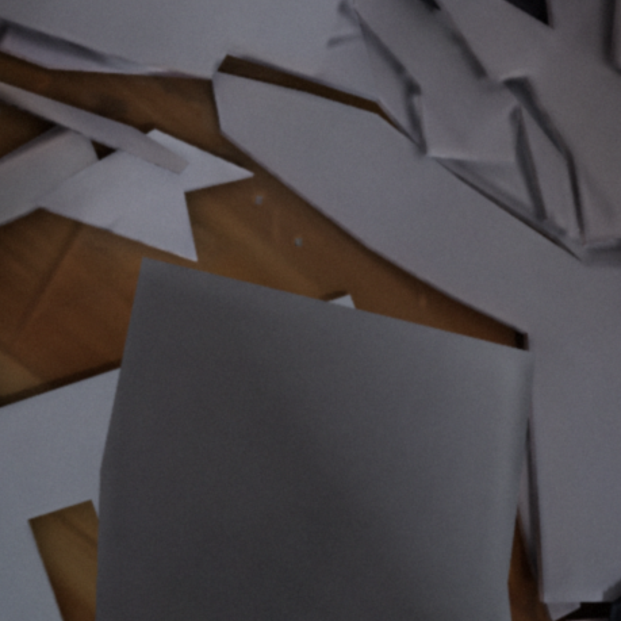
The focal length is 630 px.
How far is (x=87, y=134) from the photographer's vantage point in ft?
0.805

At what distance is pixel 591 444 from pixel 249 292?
23.9cm

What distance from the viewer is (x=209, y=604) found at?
0.076 metres

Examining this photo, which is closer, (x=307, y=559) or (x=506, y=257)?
(x=307, y=559)

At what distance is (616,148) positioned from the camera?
12.05 inches

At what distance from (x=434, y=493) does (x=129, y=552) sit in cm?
4.0

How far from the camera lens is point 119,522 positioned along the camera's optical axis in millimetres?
76

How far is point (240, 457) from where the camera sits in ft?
0.253

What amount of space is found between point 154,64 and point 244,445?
0.221 meters

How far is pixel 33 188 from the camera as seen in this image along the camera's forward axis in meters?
0.238

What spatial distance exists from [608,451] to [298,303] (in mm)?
241

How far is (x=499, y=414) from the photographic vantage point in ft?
0.260

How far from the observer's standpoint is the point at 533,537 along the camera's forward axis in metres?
0.259

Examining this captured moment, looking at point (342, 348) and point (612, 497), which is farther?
point (612, 497)

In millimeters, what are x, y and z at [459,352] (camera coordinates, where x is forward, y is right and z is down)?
(79, 18, 6)

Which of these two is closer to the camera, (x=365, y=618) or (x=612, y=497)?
(x=365, y=618)

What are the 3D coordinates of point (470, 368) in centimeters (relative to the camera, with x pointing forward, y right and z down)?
(7.9, 2.0, 0.8)

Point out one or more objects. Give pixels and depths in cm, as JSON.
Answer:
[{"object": "white foam offcut", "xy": [560, 305], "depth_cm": 28.4}, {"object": "broad strip", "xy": [292, 535], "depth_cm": 7.7}, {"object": "notched white offcut", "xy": [117, 186], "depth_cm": 24.6}]
